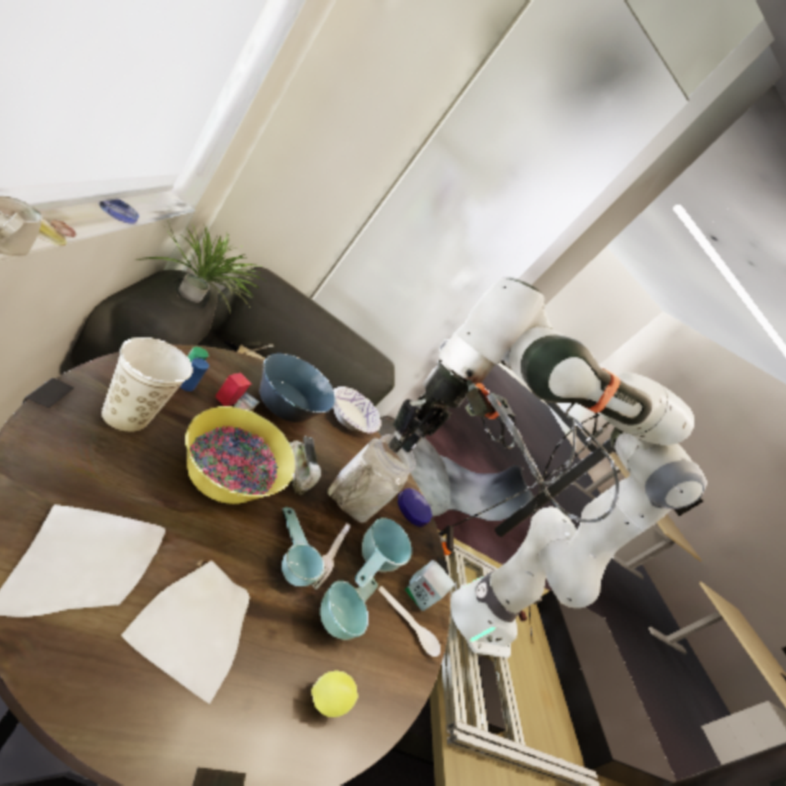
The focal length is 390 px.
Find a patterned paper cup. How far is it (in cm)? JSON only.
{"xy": [141, 383], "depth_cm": 52.8}
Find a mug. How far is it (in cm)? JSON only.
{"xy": [13, 226], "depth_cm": 82.5}
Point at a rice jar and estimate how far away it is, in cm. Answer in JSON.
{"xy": [357, 495], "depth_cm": 74.6}
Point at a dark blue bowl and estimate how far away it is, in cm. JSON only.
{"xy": [297, 393], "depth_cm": 92.8}
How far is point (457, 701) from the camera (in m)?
0.894
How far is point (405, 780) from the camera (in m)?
1.536
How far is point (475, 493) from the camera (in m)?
2.505
